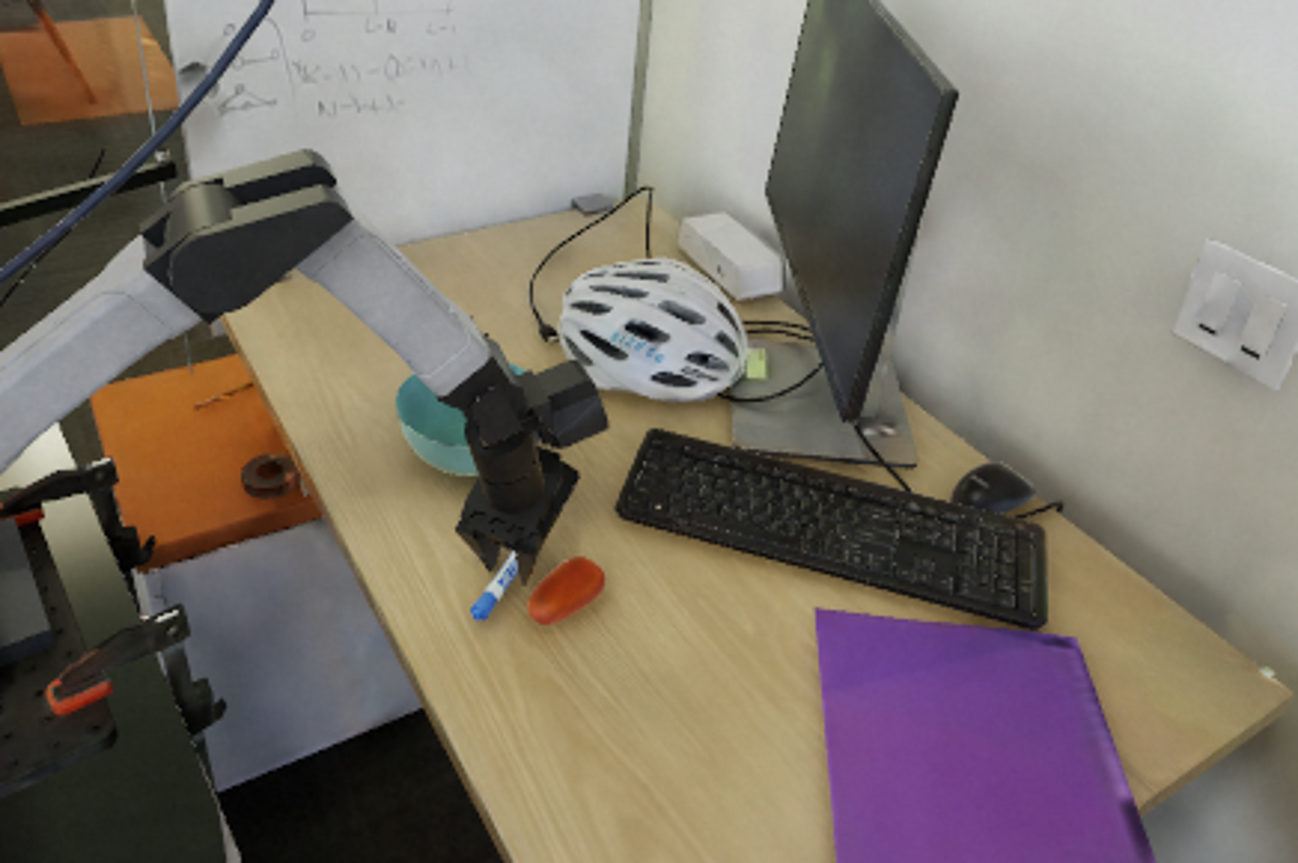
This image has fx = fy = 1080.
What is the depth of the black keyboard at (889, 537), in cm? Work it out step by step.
Actual span: about 44.8 cm
Opposite edges: (631, 469), (1047, 580)
Span in the image = sqrt((1047 - 631)^2 + (580 - 469)^2) = 431 px
Depth = focal length * actual span / span in the image = 1080 * 44.8 / 431 = 112.3 cm
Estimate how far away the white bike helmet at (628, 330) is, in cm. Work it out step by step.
Actual span: about 24.2 cm
Opposite edges: (556, 330), (744, 330)
Span in the image = 744 - 556 = 188 px
Depth = focal length * actual span / span in the image = 1080 * 24.2 / 188 = 139.0 cm
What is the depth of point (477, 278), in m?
1.59
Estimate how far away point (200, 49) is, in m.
1.40
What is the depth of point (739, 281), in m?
1.55
